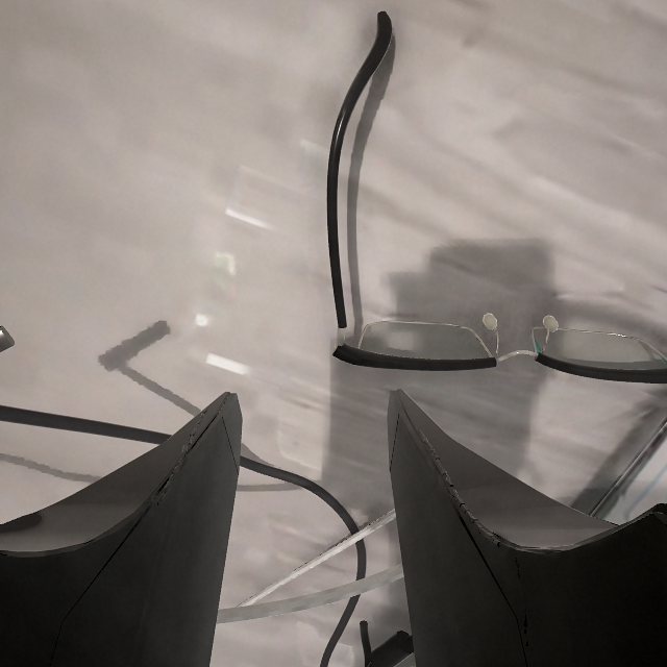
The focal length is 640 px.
<question>From this vantage point, how far off is the eyeglasses at (642,363), in millimetres?</question>
<answer>246 mm</answer>
<question>Estimate how far from the lens the spot at (291,256) is. Measure in millimetres.</question>
<answer>255 mm</answer>
<question>I want to know how far the spot at (183,54) is from the camera. Measure in millimetres.</question>
<answer>220 mm</answer>
<question>Can you estimate how far the eyeglasses at (642,363) is from the spot at (158,253), in millimetres?</question>
<answer>194 mm</answer>
